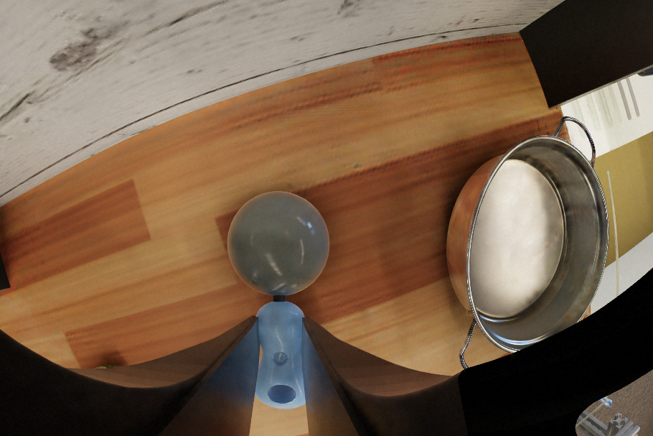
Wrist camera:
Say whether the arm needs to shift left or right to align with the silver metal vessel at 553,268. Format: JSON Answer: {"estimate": "right"}
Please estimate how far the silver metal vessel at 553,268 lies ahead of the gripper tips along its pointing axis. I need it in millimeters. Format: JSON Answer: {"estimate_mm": 27}
